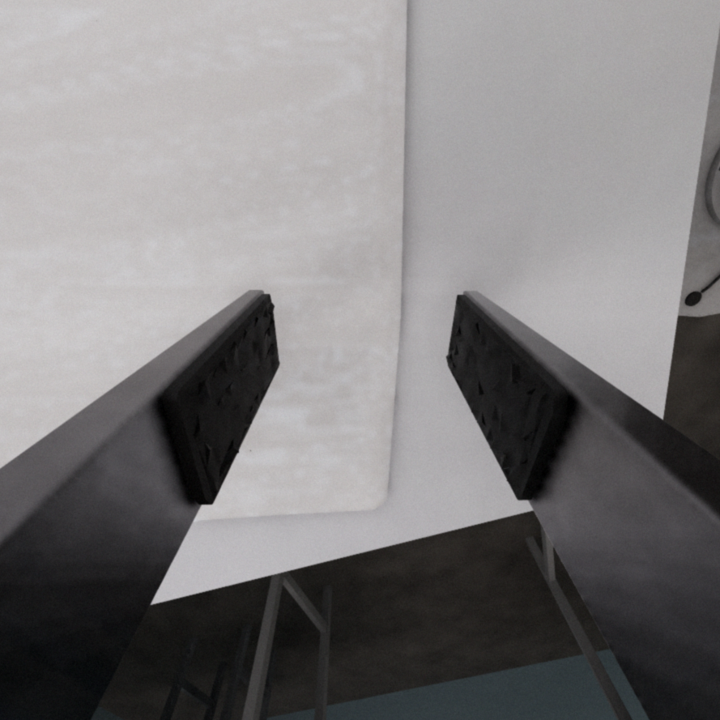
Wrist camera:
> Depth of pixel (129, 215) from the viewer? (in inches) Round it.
4in
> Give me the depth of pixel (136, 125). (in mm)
97mm
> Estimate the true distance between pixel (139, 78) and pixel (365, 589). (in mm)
1777mm
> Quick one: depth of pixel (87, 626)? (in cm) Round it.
3cm
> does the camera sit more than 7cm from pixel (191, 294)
yes
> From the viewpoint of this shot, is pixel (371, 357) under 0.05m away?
no
